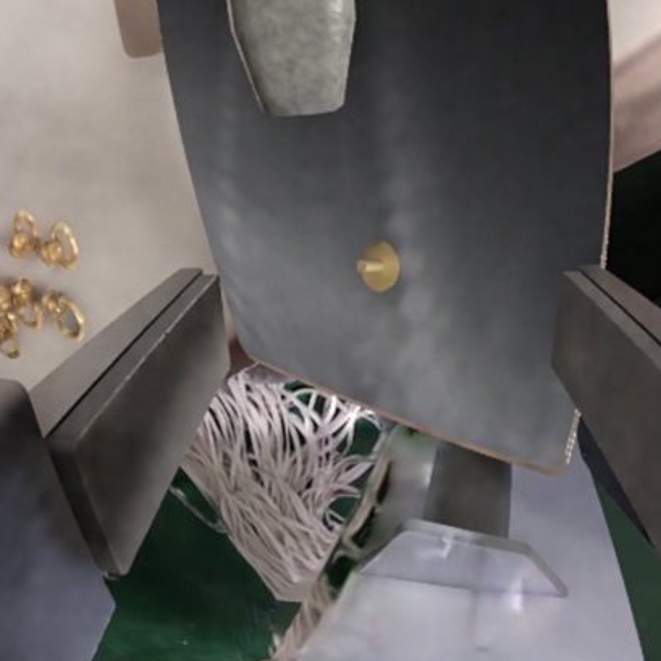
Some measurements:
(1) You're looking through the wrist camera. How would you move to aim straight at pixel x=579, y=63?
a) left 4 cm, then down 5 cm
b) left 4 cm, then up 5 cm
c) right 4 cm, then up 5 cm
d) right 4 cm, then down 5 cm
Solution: c)
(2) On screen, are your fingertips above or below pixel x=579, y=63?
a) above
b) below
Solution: b)
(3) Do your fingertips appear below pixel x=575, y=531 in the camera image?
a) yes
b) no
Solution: b)
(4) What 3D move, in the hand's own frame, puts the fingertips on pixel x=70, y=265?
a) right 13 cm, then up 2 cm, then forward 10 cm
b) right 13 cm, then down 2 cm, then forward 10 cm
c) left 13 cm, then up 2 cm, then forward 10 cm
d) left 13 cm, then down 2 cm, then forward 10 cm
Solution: d)
